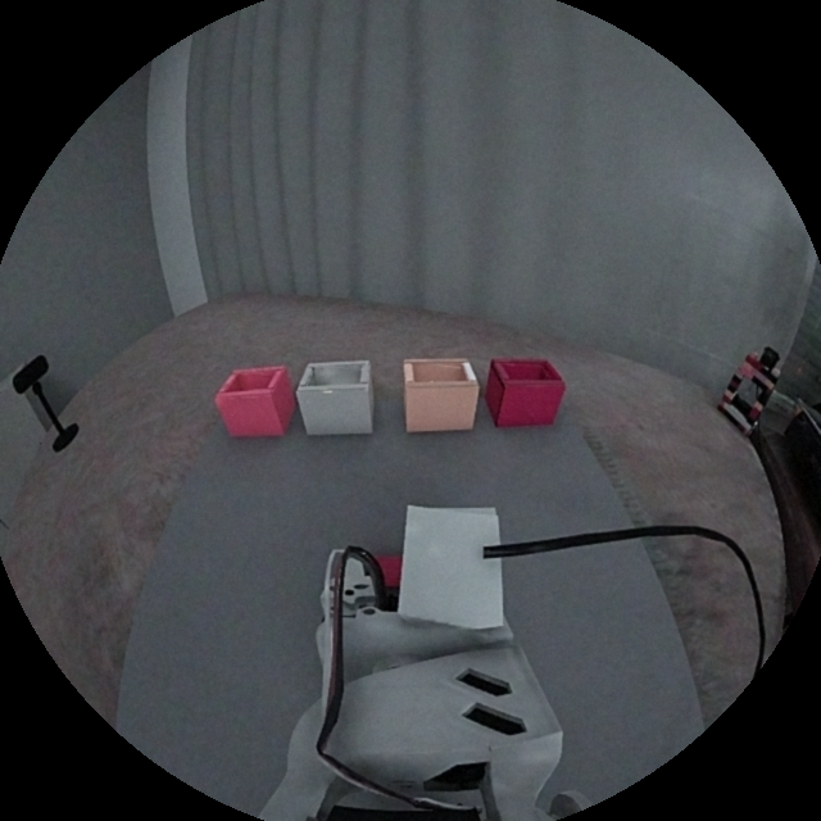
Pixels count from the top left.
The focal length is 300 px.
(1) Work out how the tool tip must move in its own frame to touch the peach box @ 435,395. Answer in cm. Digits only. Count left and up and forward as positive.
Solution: [-3.0, 10.8, 7.4]
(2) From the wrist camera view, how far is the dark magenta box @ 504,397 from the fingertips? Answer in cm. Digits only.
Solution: 16.2
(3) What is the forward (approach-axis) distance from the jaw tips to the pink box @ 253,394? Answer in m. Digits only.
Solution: 0.062
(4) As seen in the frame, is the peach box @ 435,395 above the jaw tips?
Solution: yes
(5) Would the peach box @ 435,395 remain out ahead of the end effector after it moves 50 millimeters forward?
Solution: yes
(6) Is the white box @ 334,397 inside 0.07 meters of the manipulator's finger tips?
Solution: no
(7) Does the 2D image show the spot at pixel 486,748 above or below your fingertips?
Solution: below
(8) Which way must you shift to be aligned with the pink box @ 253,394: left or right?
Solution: left
